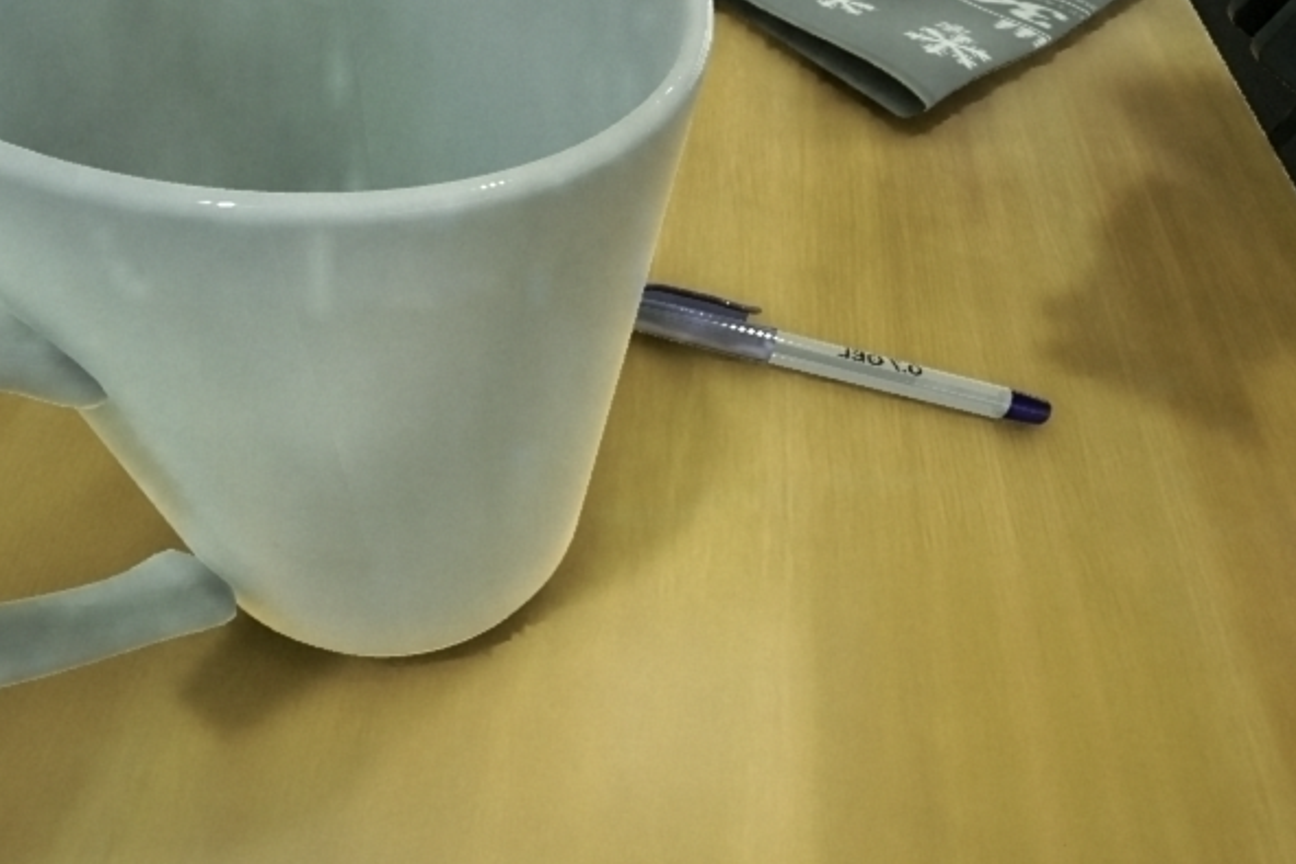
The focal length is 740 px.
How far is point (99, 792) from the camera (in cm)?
14.2
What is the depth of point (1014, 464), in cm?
22.6
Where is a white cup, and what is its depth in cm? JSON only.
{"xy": [110, 97], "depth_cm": 11.1}
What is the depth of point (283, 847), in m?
0.14
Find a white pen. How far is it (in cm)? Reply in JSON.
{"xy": [918, 381], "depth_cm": 22.3}
